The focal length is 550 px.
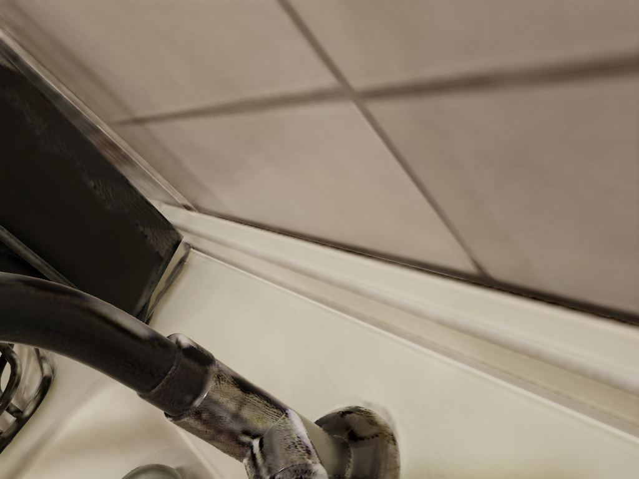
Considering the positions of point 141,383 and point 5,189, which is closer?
point 141,383

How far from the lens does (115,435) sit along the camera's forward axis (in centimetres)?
38.3

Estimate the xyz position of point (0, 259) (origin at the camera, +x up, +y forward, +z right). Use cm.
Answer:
(-1.1, 31.0, -17.9)

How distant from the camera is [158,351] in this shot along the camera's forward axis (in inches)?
6.04

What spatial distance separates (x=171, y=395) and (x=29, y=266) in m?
0.210

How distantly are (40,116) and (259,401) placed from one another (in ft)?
0.792

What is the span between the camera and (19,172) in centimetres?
31.6

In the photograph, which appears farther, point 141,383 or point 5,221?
point 5,221

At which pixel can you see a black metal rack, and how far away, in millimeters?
(31,410), 401 millimeters

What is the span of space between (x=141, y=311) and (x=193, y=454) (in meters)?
0.099

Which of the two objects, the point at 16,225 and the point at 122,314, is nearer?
the point at 122,314

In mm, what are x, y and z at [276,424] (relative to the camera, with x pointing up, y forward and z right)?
(-58, 174, -13)

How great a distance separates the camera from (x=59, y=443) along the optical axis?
376 mm

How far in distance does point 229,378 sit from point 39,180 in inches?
8.70

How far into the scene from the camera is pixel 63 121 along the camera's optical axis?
33.1cm

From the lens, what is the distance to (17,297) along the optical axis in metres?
0.132

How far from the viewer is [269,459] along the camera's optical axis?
16.2 cm

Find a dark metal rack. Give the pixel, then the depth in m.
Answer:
(16, 375), 0.396 m

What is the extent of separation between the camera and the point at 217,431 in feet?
0.539
